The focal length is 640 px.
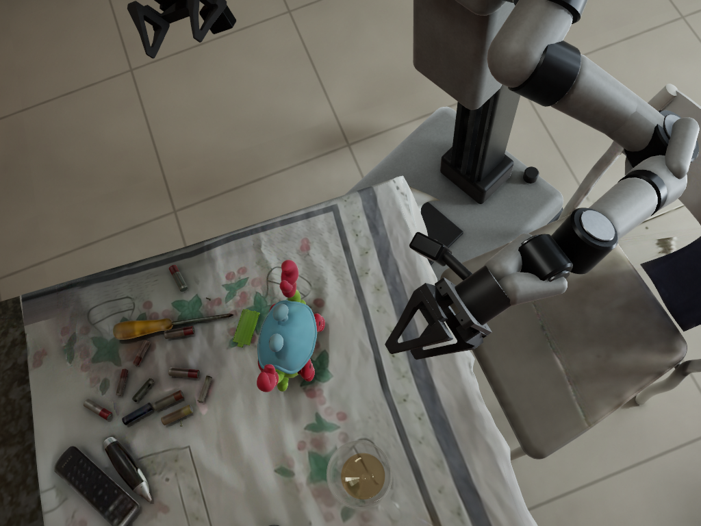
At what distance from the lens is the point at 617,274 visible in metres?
1.398

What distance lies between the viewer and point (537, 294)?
73.5 centimetres

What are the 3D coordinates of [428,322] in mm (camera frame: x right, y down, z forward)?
(88, 67, 717)

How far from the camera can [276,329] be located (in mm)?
951

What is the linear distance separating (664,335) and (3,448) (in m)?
1.275

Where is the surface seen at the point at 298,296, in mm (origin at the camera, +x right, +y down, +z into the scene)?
(-81, 52, 994)

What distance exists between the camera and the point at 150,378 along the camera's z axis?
1.046 m

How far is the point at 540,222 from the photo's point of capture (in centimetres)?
175.0

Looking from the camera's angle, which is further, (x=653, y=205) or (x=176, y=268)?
(x=176, y=268)

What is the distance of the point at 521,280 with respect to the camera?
28.75 inches

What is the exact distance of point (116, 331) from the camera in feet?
3.454

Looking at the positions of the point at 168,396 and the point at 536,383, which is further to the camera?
the point at 536,383

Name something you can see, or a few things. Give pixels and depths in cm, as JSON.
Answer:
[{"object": "green rectangular block", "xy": [242, 334], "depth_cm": 105.9}, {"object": "clear stemmed glass", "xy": [358, 470], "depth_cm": 87.7}, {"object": "black remote control", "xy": [109, 492], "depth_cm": 97.3}]

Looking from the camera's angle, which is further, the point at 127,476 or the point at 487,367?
the point at 487,367

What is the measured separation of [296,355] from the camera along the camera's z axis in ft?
3.115

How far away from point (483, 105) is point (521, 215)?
466 mm

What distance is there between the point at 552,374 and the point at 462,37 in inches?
28.00

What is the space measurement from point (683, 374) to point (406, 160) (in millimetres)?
905
